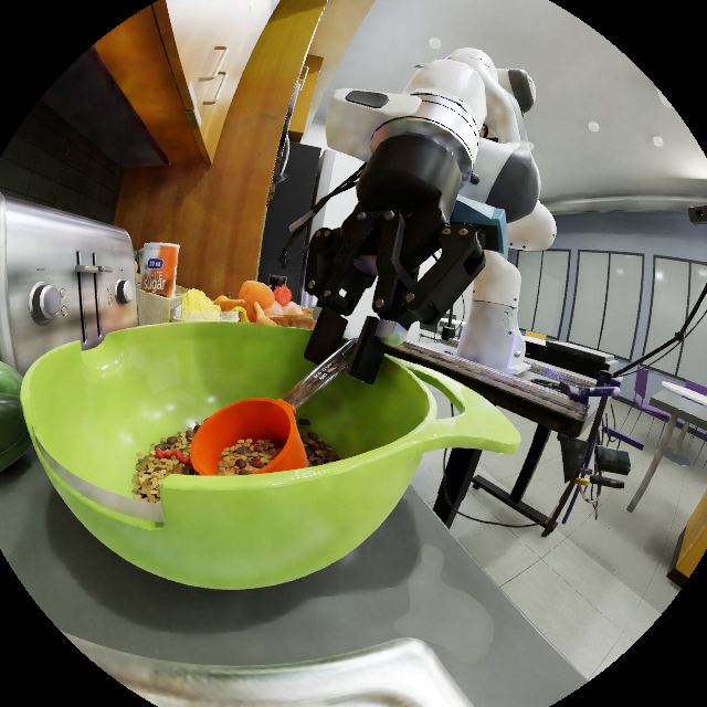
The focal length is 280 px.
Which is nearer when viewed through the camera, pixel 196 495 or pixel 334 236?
pixel 196 495

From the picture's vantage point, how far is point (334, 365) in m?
0.171

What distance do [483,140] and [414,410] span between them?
12.03 inches

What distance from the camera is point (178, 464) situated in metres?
0.136

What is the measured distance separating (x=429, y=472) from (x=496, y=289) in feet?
4.437

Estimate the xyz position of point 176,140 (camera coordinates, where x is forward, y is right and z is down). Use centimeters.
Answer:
(43.5, -42.8, -51.4)

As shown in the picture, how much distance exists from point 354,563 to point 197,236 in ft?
2.695

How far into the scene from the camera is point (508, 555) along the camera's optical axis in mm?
882

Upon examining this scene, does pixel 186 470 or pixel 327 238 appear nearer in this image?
pixel 186 470

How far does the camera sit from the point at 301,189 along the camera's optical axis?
1.251m

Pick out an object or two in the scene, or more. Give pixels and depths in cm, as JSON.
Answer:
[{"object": "green bowl", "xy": [379, 431], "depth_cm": 16.1}]

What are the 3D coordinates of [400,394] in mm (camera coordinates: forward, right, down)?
(152, 26, 23)

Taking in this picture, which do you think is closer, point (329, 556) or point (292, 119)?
point (329, 556)

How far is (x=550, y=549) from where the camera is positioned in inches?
33.95

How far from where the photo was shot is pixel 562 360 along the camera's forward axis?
2.520ft

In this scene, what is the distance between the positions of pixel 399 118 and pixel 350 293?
141 millimetres

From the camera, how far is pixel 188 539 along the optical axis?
39mm

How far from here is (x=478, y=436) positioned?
0.078 m
